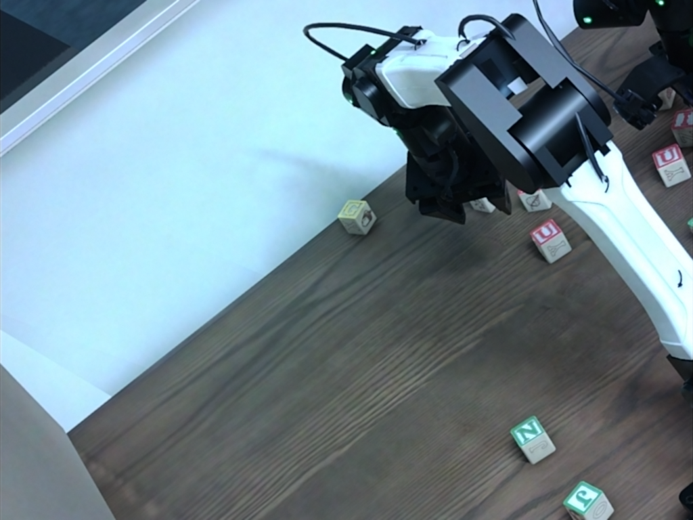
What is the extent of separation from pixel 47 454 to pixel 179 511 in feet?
0.561

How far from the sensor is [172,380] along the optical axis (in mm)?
2067

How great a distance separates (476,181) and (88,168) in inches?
19.49

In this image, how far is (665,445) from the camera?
5.352 feet

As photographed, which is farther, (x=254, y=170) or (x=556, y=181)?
(x=254, y=170)

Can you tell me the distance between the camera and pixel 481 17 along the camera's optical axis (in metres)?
1.402

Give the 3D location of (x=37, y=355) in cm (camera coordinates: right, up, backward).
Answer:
(-37.4, -11.6, -202.8)

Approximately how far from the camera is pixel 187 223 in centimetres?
204.1

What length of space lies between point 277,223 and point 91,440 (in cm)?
35.4

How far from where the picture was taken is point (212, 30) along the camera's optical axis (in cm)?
194.7

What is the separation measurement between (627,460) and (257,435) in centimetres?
47.0

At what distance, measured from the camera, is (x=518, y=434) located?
1.692 metres

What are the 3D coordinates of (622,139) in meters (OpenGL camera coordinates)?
(0.326, 0.142, -1.980)

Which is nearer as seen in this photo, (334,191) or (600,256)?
(600,256)

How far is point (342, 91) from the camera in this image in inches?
68.19

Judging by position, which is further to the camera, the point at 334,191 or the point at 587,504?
the point at 334,191

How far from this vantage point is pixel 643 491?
1.606m
